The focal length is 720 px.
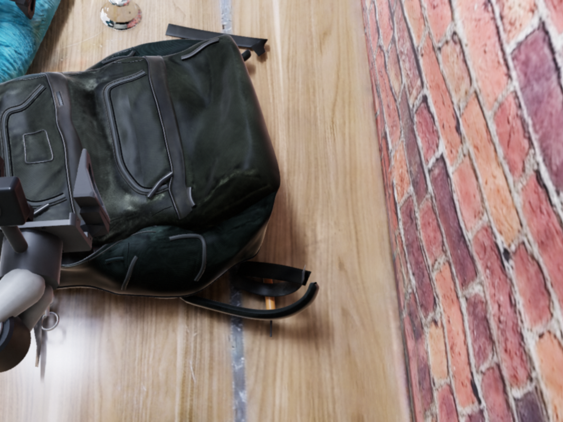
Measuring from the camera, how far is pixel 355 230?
120.6 centimetres

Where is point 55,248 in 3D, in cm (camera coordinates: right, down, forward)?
(-22.3, 3.7, 71.7)

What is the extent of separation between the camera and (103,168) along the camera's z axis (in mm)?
1045

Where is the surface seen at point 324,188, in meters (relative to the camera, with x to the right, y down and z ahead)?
(0.074, -0.039, 1.234)

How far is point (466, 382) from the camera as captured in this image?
3.095ft

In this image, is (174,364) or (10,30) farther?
(10,30)

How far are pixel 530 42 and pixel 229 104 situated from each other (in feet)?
1.52

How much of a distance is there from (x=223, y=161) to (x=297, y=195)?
0.22 meters

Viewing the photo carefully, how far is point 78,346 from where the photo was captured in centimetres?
105.9

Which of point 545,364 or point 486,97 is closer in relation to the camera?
point 545,364

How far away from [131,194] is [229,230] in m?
0.15

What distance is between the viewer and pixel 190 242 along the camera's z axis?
3.402 feet

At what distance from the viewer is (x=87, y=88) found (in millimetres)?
1097

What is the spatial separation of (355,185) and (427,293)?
10.05 inches

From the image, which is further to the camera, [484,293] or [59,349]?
[59,349]

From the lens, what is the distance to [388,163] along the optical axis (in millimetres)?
1247

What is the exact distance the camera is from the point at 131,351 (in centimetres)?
106.6

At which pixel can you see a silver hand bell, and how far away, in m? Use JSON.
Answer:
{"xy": [130, 10], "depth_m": 1.314}
